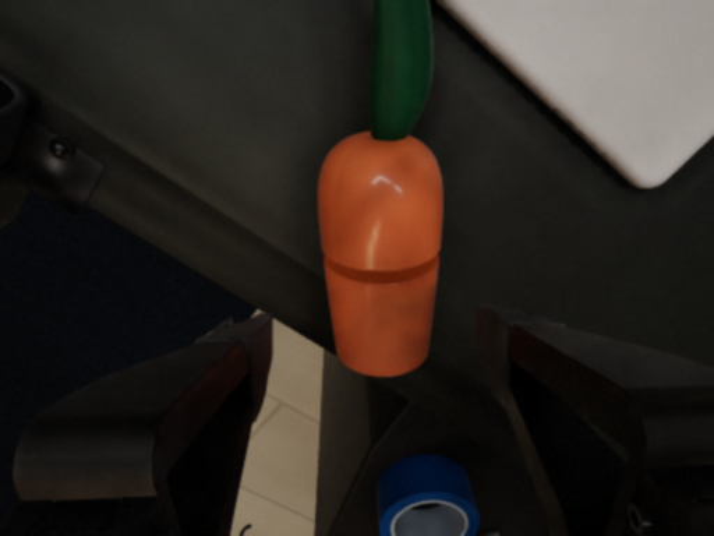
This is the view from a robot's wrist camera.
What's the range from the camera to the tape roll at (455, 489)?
48.3 centimetres

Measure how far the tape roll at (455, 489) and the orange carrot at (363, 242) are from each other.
42.0 centimetres

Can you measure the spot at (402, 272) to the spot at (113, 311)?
106.6 centimetres

